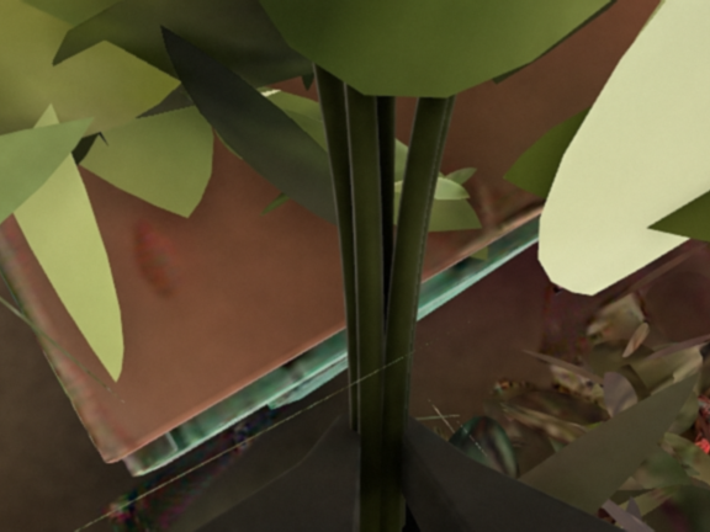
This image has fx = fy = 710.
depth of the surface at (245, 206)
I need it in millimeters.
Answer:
182
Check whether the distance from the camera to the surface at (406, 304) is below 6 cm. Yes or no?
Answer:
no
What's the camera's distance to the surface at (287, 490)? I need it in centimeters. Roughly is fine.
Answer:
8
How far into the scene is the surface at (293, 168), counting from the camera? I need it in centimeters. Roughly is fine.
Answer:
13
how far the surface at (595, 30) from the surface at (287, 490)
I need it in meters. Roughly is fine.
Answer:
0.17
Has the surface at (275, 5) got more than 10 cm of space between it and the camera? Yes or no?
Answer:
no
